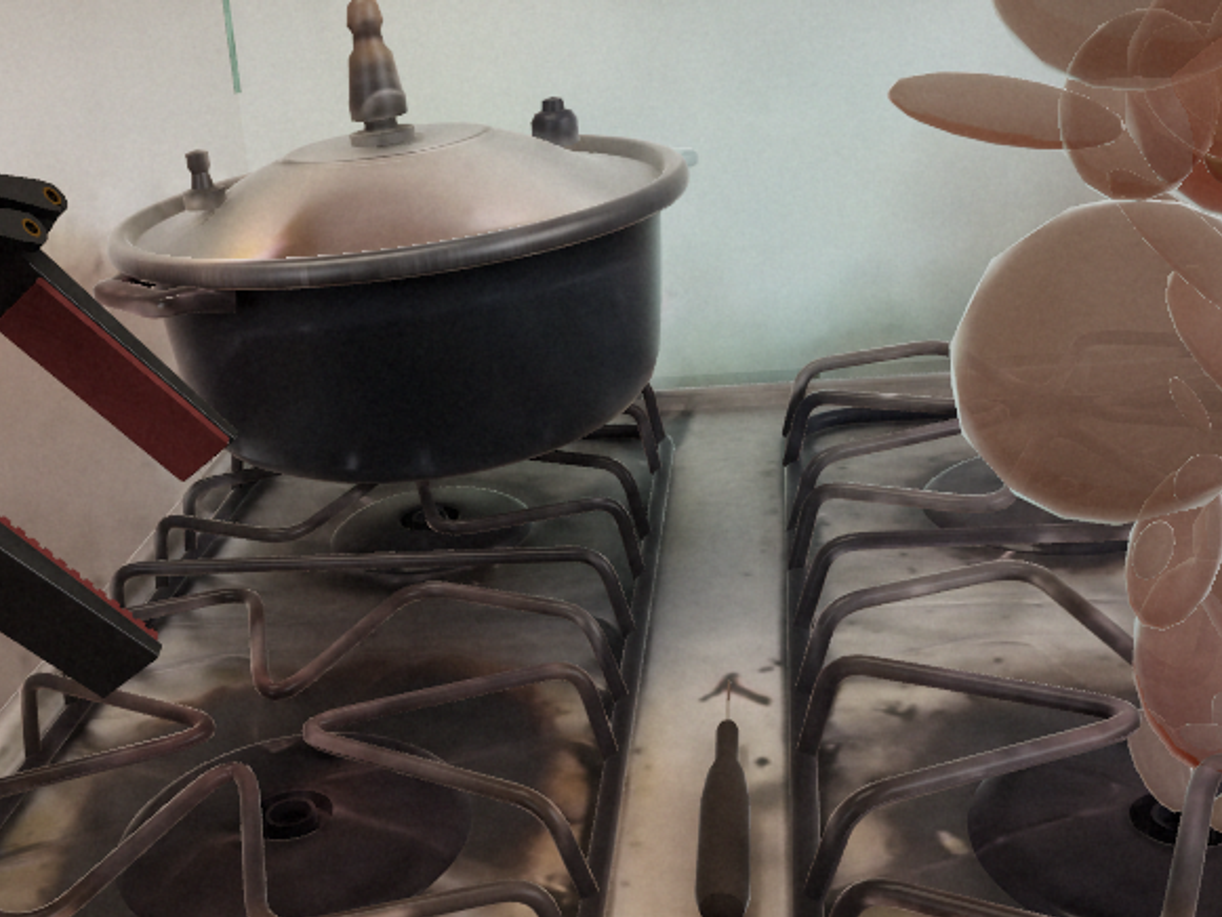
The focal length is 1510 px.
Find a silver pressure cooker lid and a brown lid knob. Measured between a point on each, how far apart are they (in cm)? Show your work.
Silver pressure cooker lid: pixel (453, 211), depth ≈ 57.3 cm
Brown lid knob: pixel (373, 59), depth ≈ 61.5 cm
Gap across the image ≈ 8.0 cm
Depth gap = 61.5 - 57.3 = 4.2 cm
Total distance = √(gap across the image² + depth gap²) = √(8.0² + 4.2²) = 9.0 cm
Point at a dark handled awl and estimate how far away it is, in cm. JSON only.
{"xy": [724, 787], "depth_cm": 44.4}
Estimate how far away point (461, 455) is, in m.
0.596
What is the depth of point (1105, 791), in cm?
43.3
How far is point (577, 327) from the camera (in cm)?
58.8
